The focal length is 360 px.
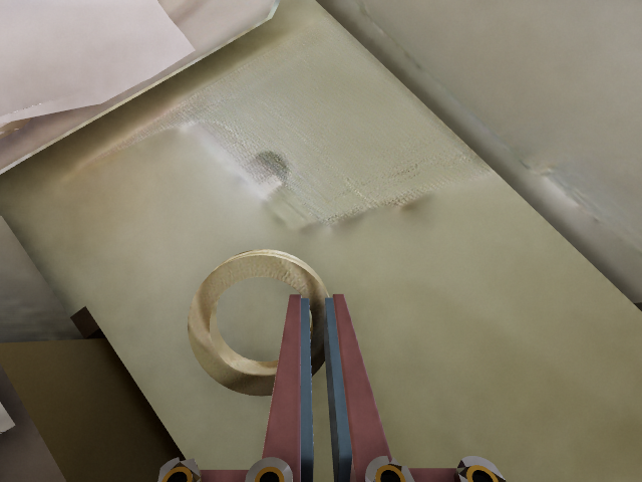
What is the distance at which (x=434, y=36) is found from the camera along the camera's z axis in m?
0.24

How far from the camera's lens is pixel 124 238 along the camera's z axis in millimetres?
201

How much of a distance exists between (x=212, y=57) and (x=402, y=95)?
0.13m

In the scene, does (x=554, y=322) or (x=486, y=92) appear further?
(x=486, y=92)

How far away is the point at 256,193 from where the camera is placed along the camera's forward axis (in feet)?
0.69

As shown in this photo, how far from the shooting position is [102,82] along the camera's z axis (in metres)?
0.20

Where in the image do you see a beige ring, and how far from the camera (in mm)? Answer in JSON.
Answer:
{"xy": [232, 374], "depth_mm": 137}

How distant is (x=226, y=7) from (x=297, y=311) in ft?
0.62

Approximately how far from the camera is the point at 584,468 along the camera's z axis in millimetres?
181

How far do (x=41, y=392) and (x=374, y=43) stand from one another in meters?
0.30

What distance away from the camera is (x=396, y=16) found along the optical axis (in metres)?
0.25

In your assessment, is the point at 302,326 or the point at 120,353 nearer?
the point at 302,326

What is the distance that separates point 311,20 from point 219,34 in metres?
0.07

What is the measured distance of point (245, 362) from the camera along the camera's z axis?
0.480 ft

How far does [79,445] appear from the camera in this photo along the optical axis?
0.415 feet

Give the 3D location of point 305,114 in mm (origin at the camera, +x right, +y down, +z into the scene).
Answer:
(-10, -79, 224)

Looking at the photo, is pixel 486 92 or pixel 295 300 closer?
pixel 295 300

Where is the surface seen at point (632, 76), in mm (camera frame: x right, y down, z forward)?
(137, -73, 166)
